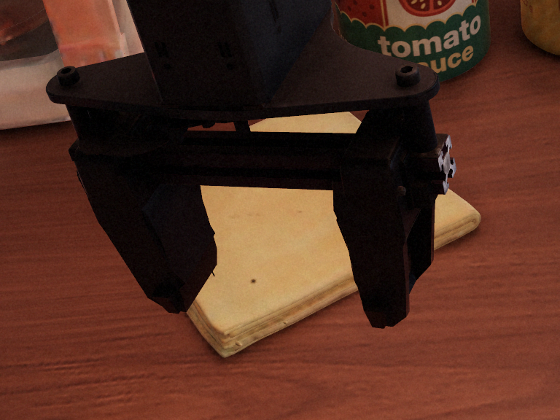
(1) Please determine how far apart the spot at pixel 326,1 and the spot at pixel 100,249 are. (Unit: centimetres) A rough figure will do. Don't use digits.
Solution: twenty-two centimetres
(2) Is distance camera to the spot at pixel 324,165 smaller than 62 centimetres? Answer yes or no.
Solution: yes
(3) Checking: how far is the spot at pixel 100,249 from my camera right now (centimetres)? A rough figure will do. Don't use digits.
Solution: fifty-three centimetres
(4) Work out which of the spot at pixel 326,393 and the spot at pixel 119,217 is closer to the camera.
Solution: the spot at pixel 119,217
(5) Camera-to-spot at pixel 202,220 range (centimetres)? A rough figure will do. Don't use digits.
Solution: thirty-seven centimetres
